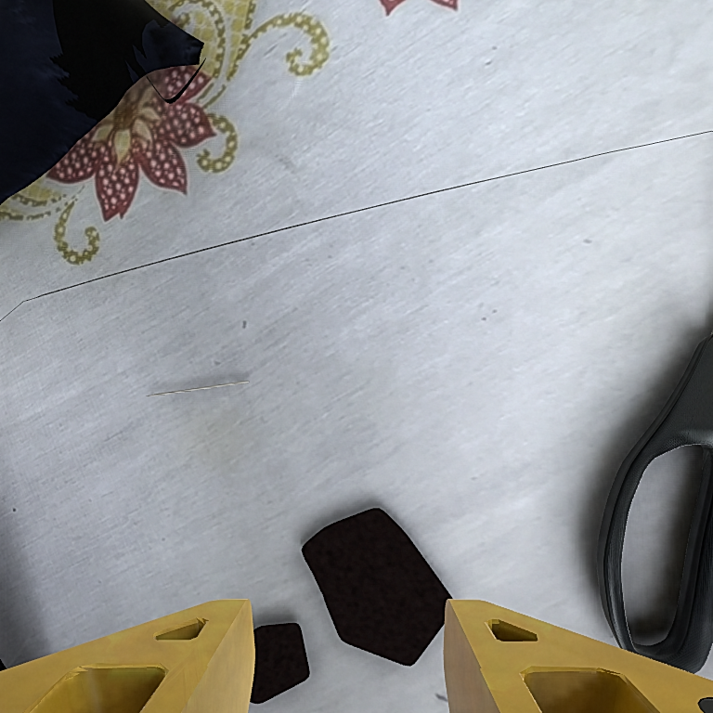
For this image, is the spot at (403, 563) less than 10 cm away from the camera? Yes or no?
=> no
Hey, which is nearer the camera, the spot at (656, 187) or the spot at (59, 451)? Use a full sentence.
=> From the camera's viewpoint, the closer of the spot at (656, 187) and the spot at (59, 451) is the spot at (656, 187).
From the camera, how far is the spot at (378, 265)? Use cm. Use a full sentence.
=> The spot at (378, 265) lies at roughly 18.8 cm from the camera.
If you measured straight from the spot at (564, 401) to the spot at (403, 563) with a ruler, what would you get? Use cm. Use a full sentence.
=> The real-world distance between the spot at (564, 401) and the spot at (403, 563) is approximately 6.5 cm.
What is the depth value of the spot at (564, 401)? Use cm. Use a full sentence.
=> The camera sees the spot at (564, 401) at a depth of 17.4 cm.
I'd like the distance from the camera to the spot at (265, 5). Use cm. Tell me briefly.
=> The depth of the spot at (265, 5) is 20.3 cm.
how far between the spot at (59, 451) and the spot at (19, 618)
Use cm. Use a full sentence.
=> The distance from the spot at (59, 451) to the spot at (19, 618) is 5.7 cm.
